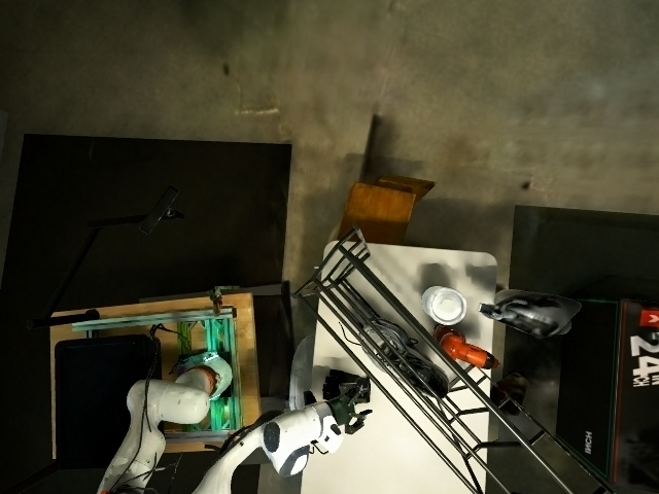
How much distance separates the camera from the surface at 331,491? approximately 132 cm
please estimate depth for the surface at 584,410 approximately 176 cm
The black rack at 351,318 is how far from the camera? approximately 72 cm
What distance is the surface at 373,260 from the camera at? approximately 137 cm
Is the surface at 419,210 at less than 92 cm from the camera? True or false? false
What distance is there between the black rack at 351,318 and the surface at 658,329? approximately 156 cm
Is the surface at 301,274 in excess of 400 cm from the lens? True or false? false
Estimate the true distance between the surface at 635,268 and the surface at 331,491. approximately 191 cm
